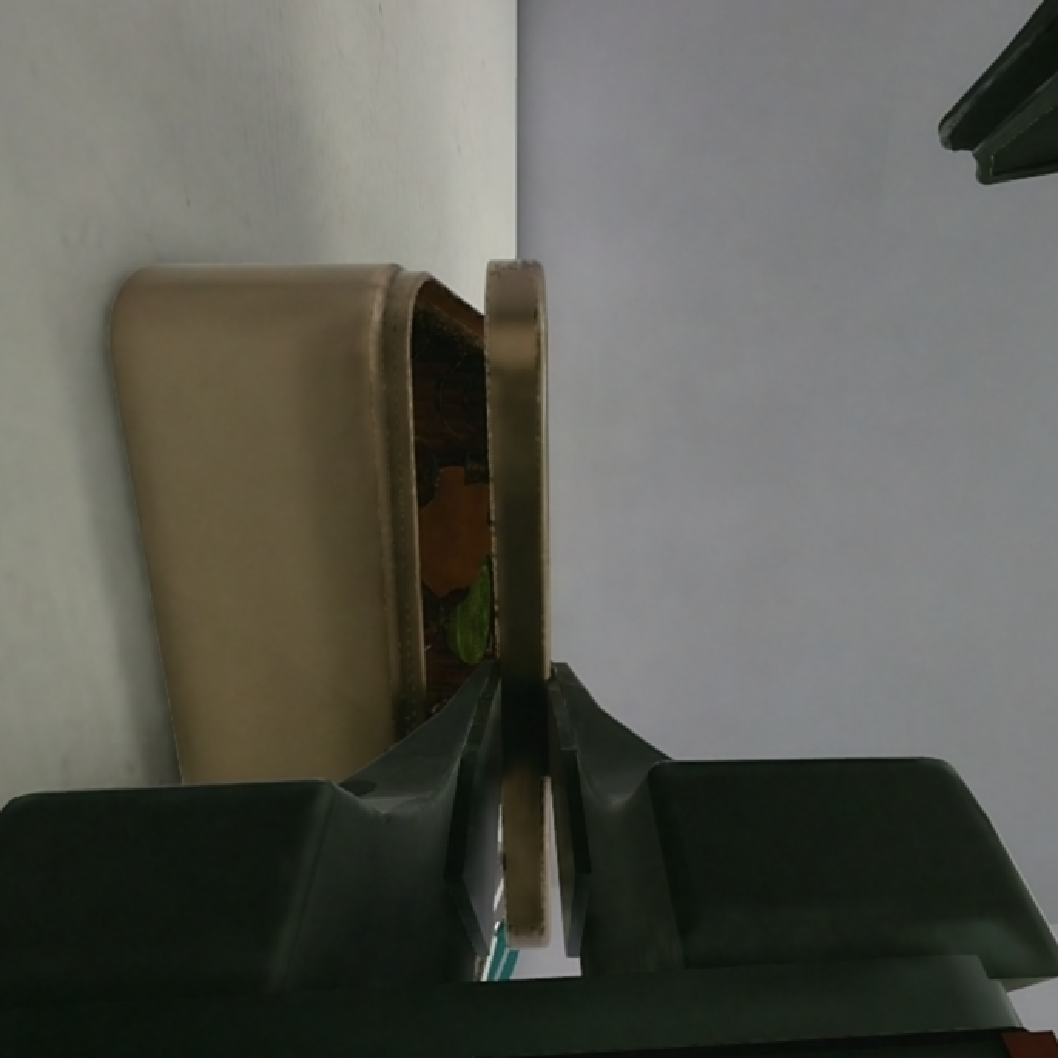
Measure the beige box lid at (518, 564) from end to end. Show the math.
Physical size ~ 16.7 cm
Edges: (514, 259), (524, 950)
Size in the image = sqrt((524 - 514)**2 + (950 - 259)**2) = 691 px
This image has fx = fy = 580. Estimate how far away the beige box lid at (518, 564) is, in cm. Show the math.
Depth = focal length * physical size / size in the image = 580 * 16.7 / 691 = 14.0 cm
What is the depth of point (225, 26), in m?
0.150
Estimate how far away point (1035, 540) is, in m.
0.705
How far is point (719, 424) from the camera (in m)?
0.704
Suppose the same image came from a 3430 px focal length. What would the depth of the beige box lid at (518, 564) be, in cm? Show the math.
Depth = focal length * physical size / size in the image = 3430 * 16.7 / 691 = 82.9 cm
